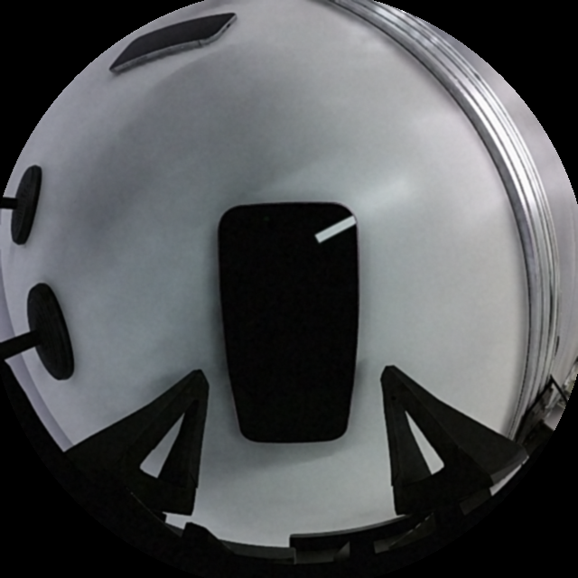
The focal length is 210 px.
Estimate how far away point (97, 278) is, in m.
0.110
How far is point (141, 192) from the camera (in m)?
0.101
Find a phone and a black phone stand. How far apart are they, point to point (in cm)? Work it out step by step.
Phone: pixel (265, 320), depth ≈ 10.2 cm
Black phone stand: pixel (61, 339), depth ≈ 10.7 cm
Offset in the image plane ≈ 20.8 cm
Depth offset = 10.7 − 10.2 = 0.5 cm
Distance = √(offset in the image plane² + depth offset²) = √(20.8² + 0.5²) = 20.8 cm
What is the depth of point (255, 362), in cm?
10.4
